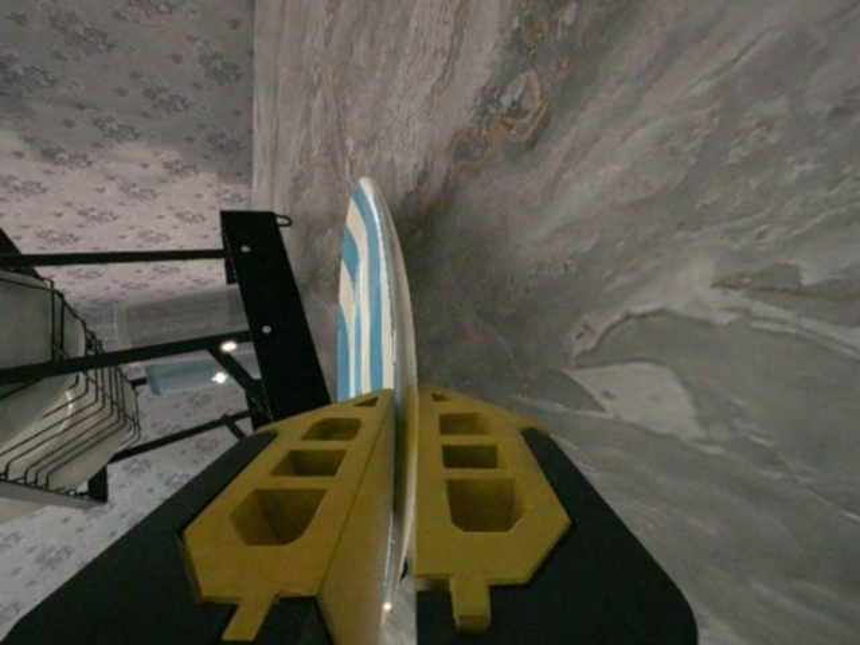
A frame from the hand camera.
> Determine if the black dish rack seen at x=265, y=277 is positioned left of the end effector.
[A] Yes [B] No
A
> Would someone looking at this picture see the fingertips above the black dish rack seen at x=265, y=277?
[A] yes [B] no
B
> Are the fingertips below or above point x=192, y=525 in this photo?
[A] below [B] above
B
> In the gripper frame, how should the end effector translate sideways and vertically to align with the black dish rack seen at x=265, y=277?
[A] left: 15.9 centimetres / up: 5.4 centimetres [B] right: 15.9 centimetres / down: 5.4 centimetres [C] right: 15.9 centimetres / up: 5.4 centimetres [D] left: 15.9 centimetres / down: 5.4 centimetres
D
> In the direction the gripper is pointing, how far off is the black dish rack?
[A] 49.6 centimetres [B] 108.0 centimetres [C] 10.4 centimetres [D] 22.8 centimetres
D
